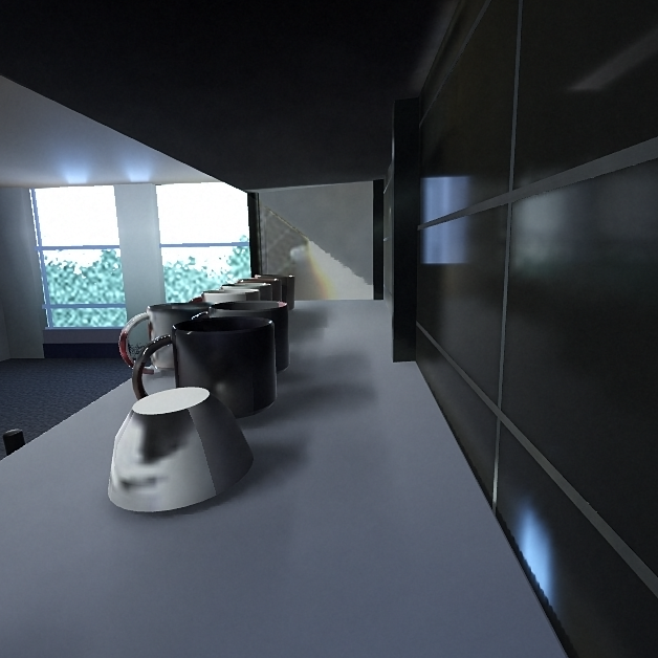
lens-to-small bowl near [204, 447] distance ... 9 inches
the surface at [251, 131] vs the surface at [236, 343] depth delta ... 7 inches
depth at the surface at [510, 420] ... 8 inches
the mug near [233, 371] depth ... 13 inches
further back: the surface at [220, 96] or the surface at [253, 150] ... the surface at [253, 150]
